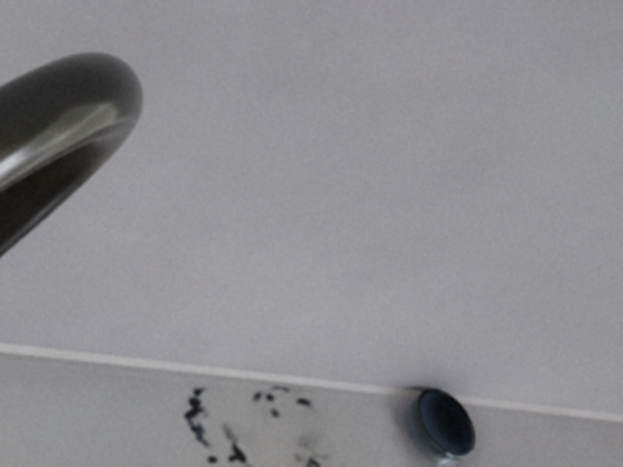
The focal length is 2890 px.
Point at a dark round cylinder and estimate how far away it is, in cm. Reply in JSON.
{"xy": [432, 428], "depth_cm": 133.5}
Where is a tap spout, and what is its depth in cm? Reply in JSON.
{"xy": [30, 142], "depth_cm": 72.0}
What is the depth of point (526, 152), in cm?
117.3
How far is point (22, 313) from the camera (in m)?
1.18
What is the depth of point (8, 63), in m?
1.01
